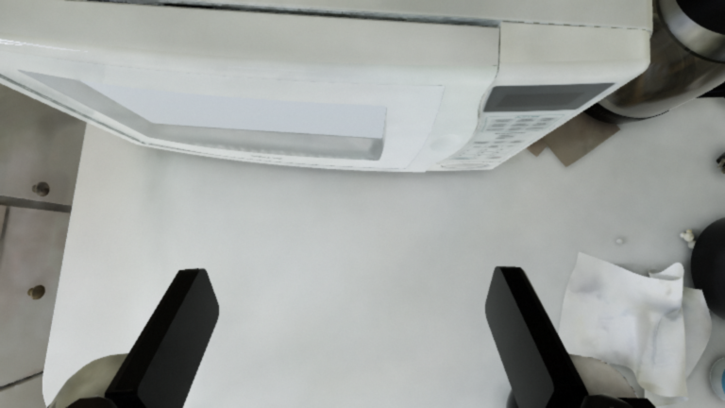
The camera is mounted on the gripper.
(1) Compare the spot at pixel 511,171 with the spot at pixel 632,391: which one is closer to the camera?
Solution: spot at pixel 632,391
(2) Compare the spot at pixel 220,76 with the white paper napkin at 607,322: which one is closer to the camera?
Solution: spot at pixel 220,76
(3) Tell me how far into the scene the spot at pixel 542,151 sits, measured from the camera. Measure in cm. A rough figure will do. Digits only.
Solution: 54
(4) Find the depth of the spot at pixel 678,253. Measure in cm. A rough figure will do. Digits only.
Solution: 51
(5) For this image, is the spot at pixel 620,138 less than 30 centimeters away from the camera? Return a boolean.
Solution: false
